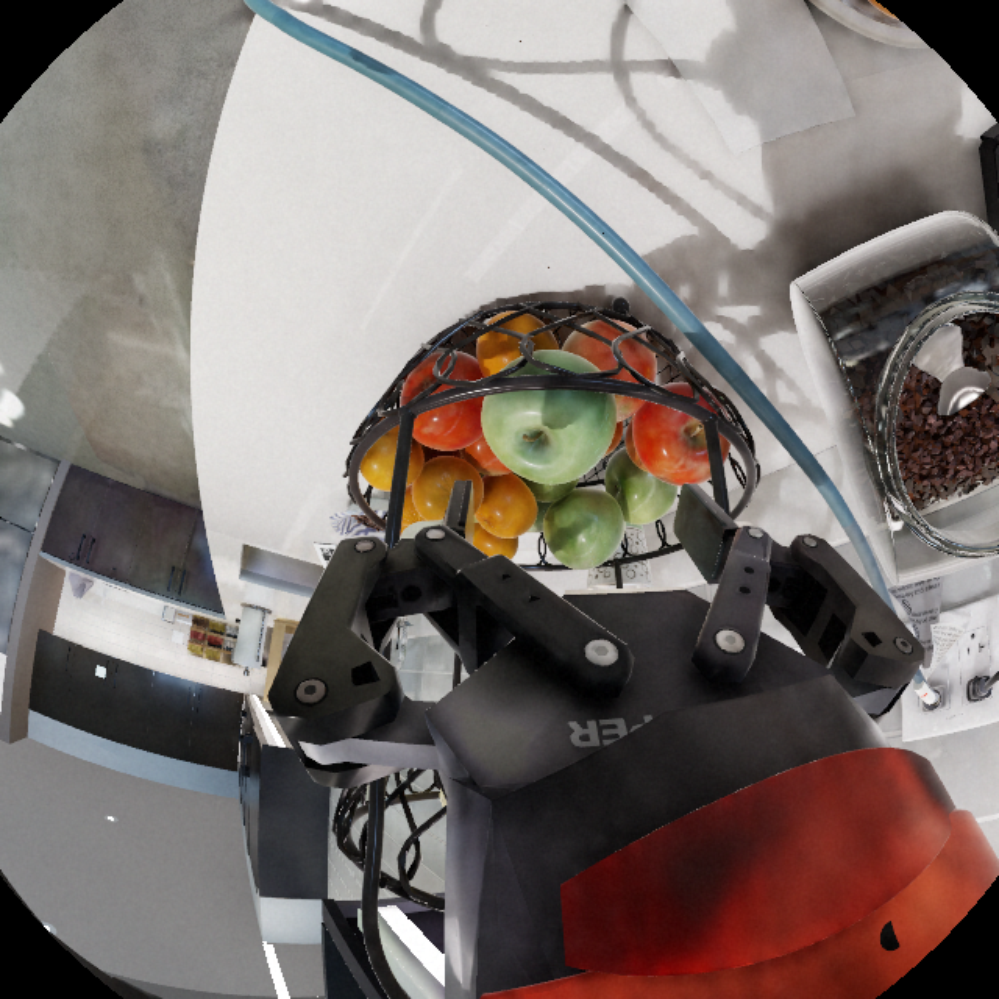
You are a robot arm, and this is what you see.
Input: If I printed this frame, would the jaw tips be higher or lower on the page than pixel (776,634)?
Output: In the frame, the jaw tips appear higher than pixel (776,634).
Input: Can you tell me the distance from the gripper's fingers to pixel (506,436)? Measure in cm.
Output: Around 5.7 centimetres, I'd say.
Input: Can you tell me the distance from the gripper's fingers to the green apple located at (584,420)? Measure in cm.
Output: Around 4.5 centimetres, I'd say.
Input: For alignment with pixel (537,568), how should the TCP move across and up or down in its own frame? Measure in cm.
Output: In gripper coordinates, pointing the fingers straight at pixel (537,568) calls for a shift of 1.0 centimetres to the right and 19.4 centimetres down.
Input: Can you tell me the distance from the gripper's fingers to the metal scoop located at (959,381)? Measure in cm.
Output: Around 25.4 centimetres, I'd say.
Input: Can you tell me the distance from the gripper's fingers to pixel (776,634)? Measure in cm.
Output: Around 38.5 centimetres, I'd say.
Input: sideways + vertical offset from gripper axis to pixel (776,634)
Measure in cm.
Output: The alignment correction needed for pixel (776,634) in the gripper frame is 27.4 centimetres to the right and 23.2 centimetres down.
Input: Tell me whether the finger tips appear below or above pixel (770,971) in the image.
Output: The finger tips appear above pixel (770,971) in the image.
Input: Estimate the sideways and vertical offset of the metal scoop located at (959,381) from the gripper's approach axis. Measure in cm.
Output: Shift 24.4 centimetres to the right and 7.2 centimetres up.
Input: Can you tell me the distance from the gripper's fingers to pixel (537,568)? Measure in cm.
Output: Around 30.0 centimetres, I'd say.
